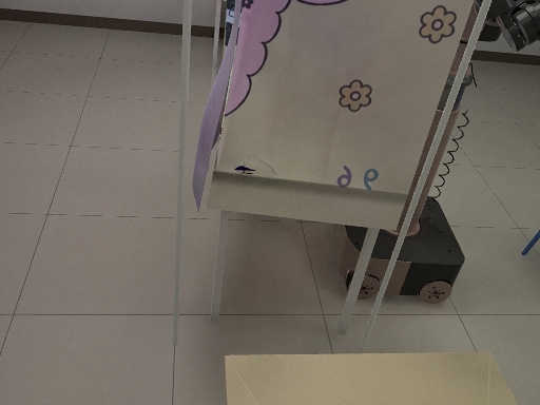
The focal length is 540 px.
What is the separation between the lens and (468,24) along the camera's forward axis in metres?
1.736

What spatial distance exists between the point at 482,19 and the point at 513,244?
1.748m

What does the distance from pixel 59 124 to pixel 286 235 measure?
5.010 ft

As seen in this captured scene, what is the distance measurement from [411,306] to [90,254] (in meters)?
1.405

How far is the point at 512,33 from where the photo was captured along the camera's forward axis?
56.68 inches

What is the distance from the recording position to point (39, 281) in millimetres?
2179

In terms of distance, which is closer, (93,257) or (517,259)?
(93,257)

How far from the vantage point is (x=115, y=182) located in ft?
9.056

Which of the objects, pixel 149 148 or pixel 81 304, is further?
pixel 149 148

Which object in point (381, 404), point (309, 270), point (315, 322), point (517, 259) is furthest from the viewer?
point (517, 259)

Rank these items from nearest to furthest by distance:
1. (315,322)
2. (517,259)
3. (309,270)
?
(315,322), (309,270), (517,259)

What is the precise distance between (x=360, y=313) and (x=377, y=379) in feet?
3.792

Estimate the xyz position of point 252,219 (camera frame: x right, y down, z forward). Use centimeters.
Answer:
(-8.6, 8.6, 266.5)

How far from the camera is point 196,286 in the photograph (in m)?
2.266

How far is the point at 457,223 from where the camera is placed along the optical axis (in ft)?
9.400

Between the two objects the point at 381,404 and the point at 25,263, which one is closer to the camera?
the point at 381,404

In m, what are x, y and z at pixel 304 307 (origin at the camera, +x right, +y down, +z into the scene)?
(0.143, 0.436, 2.249)

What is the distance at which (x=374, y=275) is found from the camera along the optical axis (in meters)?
2.236

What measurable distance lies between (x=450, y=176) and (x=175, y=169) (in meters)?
1.622

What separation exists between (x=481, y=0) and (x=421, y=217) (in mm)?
1129

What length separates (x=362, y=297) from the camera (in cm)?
231.2

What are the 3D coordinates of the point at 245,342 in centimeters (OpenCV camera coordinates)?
(-9.5, 53.4, 206.8)

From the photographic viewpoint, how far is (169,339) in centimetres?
203.5
